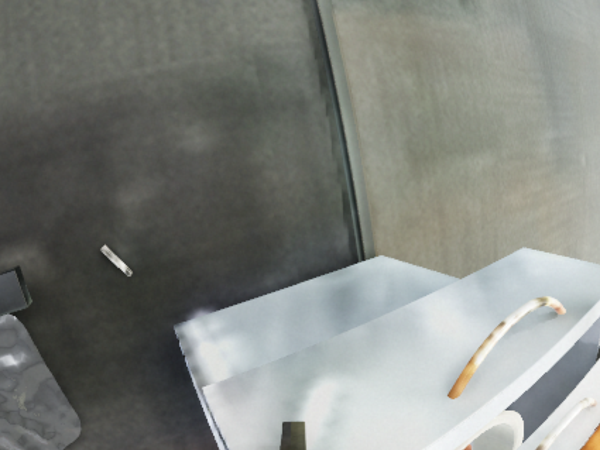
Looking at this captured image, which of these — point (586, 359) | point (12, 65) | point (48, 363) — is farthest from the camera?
point (48, 363)

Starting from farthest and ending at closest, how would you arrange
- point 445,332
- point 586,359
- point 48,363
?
point 48,363 → point 586,359 → point 445,332

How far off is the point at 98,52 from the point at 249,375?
0.502 metres

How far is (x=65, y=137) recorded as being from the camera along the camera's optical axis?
462 mm

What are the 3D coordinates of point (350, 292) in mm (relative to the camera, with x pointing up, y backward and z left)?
(-99, -540, -75)

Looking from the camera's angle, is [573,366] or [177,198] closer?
[573,366]

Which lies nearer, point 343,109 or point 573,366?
point 573,366

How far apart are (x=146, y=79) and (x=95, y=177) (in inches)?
6.42

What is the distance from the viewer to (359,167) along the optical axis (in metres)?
0.654

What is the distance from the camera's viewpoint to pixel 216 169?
1.869 ft

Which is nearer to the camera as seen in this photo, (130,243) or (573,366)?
(573,366)

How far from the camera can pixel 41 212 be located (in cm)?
45.7

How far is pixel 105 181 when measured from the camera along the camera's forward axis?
496 millimetres

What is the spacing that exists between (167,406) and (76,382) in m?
0.164

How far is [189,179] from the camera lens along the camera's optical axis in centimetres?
55.3

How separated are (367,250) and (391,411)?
0.500 metres

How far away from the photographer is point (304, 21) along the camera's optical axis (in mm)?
604

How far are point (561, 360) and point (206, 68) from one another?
2.067 ft

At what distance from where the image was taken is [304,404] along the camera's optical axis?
211mm

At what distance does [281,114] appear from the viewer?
0.606 m

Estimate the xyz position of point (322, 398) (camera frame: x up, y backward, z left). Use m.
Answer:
(-0.107, -0.214, -0.014)

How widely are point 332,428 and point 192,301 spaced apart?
0.432 metres

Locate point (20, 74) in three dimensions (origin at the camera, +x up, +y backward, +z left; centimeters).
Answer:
(23.5, -41.6, 40.6)
